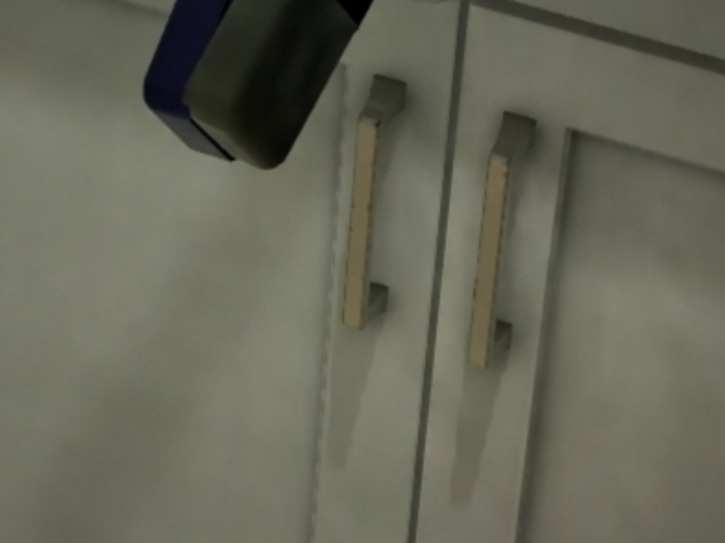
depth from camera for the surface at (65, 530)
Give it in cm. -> 212cm
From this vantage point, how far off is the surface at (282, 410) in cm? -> 200cm
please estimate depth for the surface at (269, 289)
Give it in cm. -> 195cm
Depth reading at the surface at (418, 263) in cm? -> 188cm
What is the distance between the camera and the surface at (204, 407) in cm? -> 202cm
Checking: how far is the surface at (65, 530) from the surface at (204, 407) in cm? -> 15cm
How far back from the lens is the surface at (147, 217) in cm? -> 195cm
